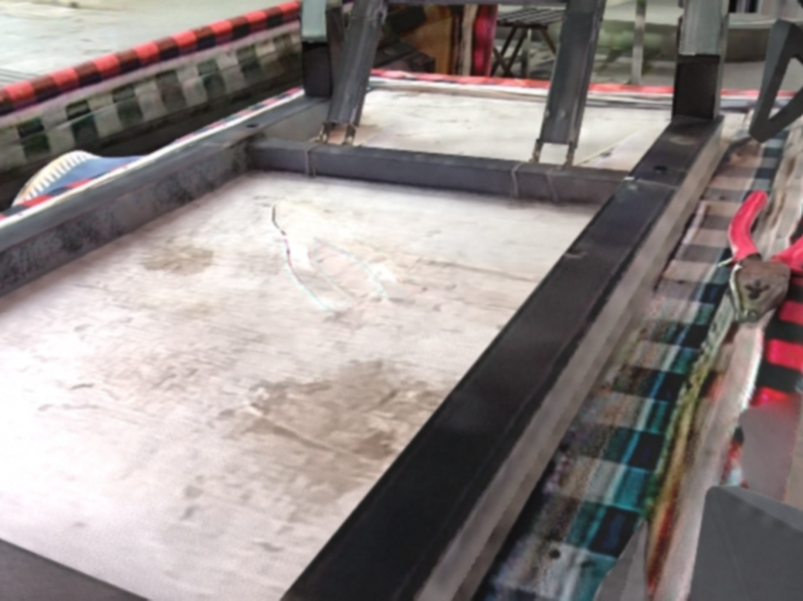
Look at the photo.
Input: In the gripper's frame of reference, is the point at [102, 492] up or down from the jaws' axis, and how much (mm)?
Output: Move the gripper 167 mm down.
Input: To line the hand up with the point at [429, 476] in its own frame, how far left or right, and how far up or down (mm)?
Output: The gripper should go 33 mm to the right and 127 mm down.
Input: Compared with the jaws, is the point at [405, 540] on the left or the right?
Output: Right, I think.
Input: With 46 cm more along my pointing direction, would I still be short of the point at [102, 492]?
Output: nope
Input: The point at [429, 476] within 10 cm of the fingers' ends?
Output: nope
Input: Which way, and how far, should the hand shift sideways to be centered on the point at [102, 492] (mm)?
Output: That's 96 mm to the left.
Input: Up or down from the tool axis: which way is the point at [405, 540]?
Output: The gripper should go down.
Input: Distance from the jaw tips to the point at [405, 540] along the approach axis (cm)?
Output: 17.2 cm more.
